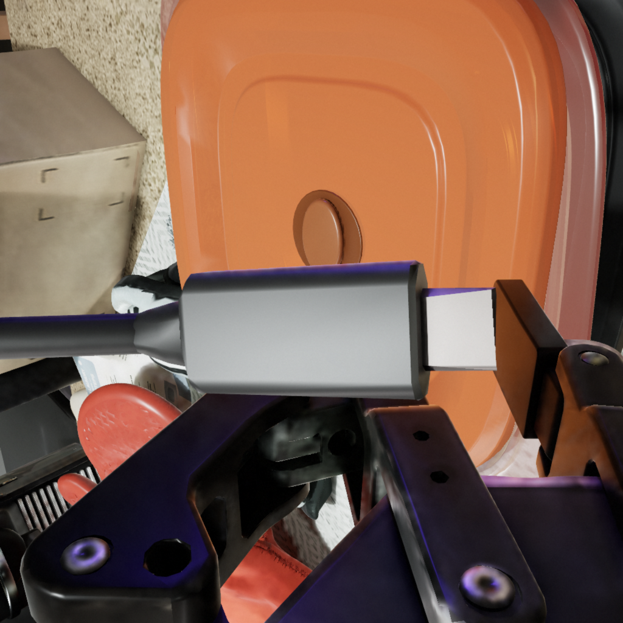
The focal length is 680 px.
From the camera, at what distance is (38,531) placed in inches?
27.56

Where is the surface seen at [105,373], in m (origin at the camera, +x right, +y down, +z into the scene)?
(-0.200, 0.061, 0.660)

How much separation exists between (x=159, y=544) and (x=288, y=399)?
0.120 ft

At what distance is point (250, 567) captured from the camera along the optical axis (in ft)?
1.65

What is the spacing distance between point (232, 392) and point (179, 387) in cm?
51.7

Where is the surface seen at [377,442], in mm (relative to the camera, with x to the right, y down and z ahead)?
(10, 19, 98)

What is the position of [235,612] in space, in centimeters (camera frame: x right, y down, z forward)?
(-6.0, 24.0, 53.9)

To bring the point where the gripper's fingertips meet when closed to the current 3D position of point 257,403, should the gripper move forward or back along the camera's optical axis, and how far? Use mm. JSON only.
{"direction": "back", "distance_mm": 59}

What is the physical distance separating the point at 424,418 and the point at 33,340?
55 millimetres

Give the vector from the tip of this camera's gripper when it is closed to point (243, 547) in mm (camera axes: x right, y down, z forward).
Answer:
(-43, 40, -57)

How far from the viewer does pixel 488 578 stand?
7.3 centimetres

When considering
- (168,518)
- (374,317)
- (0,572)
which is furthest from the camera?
(0,572)

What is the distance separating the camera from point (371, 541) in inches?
3.44

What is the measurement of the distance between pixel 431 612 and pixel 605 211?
164 millimetres

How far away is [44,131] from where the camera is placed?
1.774ft

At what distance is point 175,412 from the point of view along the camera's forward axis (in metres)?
0.54

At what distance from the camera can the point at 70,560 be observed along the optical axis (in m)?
0.08

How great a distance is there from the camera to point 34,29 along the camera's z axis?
2.166 ft

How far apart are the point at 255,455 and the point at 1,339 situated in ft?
0.20

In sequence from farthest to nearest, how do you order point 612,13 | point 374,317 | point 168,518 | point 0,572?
1. point 0,572
2. point 612,13
3. point 168,518
4. point 374,317

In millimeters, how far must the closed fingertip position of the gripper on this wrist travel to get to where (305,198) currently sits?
79

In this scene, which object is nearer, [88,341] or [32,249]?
[88,341]

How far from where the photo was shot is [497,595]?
0.232 ft

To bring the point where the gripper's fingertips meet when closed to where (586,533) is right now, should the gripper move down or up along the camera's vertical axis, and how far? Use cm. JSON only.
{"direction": "down", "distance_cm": 3.0}

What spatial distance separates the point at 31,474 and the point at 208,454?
870 mm

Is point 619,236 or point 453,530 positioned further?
point 619,236
